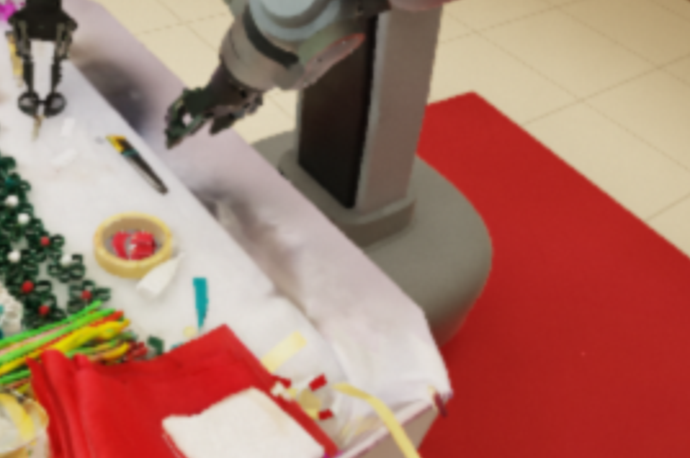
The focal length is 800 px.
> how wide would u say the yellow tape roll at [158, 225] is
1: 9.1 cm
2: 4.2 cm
1
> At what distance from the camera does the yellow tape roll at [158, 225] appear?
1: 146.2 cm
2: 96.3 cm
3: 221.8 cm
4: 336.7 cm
2
